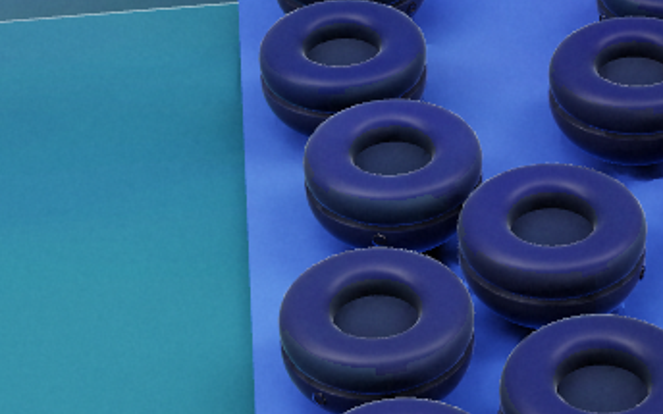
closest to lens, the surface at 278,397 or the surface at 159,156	the surface at 278,397
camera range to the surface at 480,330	94.9cm
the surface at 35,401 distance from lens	93.6cm
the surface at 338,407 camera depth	88.6cm
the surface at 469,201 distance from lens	95.1cm
